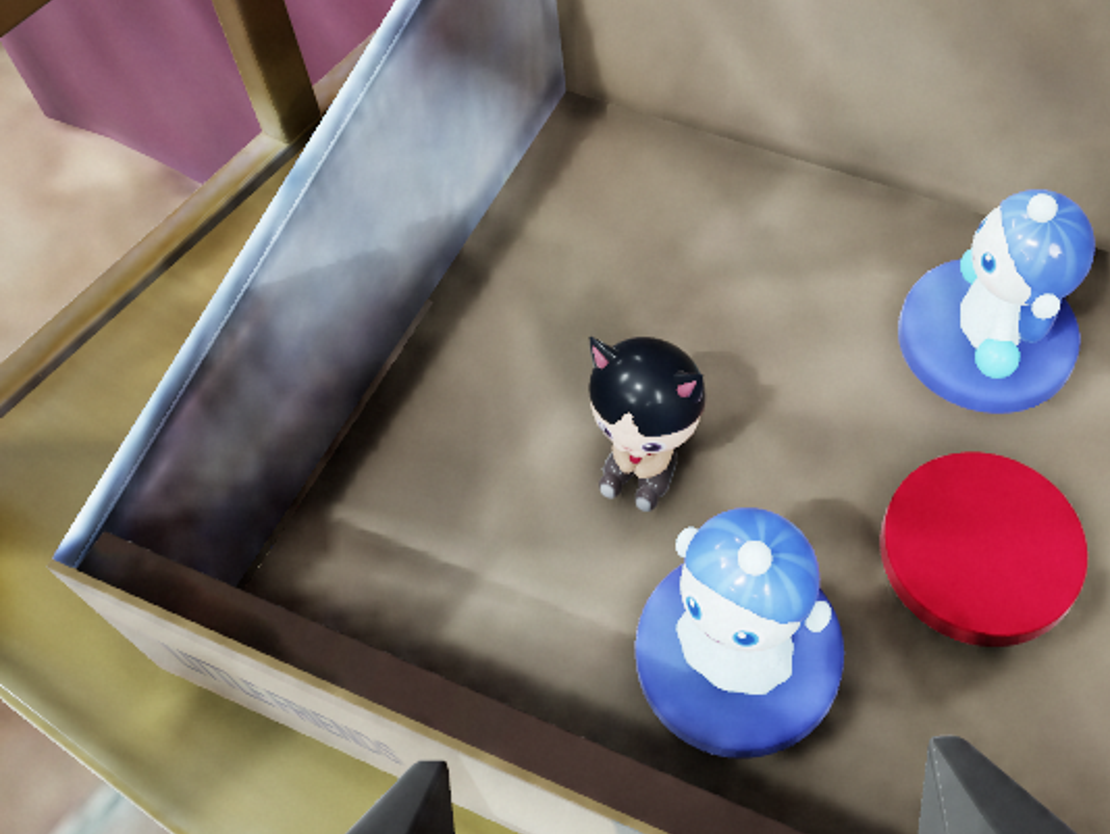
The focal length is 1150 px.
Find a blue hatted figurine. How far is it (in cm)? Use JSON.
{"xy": [994, 333], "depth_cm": 27.7}
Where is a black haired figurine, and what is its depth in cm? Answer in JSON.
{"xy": [653, 375], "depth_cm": 24.4}
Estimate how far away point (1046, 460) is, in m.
0.278
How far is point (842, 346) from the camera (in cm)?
29.7
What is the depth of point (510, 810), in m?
0.215
